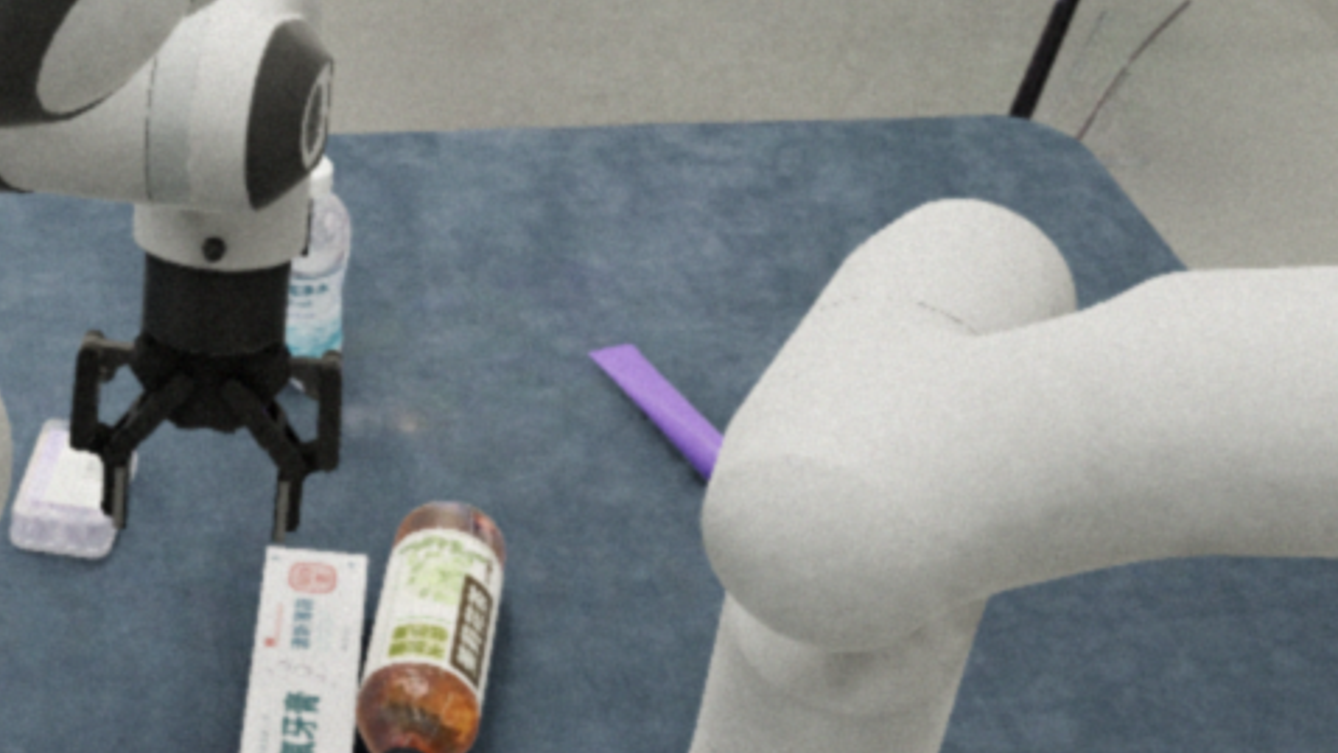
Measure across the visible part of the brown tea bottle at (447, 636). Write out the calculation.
Real size ≈ 6.5 cm
Edge pixels: (375, 623), (492, 644)
Size in the image = √((492 − 375)² + (644 − 623)²) = 119 px
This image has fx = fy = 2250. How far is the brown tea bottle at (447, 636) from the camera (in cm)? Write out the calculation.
Distance = focal length × real size ÷ size in the image = 2250 × 6.5 ÷ 119 = 122.9 cm
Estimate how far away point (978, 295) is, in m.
0.940
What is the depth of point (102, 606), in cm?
130.3
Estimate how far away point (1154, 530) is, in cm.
85.5
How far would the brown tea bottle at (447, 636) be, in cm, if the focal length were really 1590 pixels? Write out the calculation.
Distance = focal length × real size ÷ size in the image = 1590 × 6.5 ÷ 119 = 86.8 cm
